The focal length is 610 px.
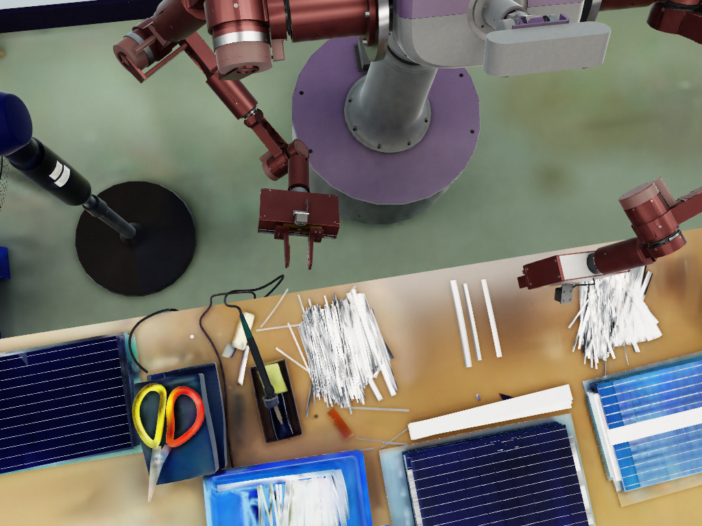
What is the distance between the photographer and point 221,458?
3.692 feet

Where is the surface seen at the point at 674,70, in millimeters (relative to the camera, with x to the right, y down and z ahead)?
(1179, -704, 2211)

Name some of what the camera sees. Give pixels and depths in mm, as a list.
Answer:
- cream block [240, 335]: 1191 mm
- floor fan [137, 235]: 1867 mm

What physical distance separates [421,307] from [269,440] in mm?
398

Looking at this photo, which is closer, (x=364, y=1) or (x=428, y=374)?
(x=364, y=1)

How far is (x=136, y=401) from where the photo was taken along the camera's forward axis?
106.4 cm

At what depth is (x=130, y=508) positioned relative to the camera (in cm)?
113.2

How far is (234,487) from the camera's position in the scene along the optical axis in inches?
44.13

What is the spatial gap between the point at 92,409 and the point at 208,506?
28.3 centimetres

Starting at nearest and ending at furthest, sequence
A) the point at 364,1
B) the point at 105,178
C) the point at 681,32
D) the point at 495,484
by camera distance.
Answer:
the point at 364,1 < the point at 681,32 < the point at 495,484 < the point at 105,178

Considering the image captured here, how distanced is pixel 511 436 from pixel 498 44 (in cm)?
77.0

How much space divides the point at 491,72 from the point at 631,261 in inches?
15.48

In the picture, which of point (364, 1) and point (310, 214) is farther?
point (310, 214)

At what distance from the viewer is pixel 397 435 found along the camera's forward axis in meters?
1.19

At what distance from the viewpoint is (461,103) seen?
1.80m

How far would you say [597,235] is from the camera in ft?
6.83

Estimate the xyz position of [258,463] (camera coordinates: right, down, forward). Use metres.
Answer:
(-0.178, 0.385, 1.164)

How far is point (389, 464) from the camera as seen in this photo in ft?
3.87
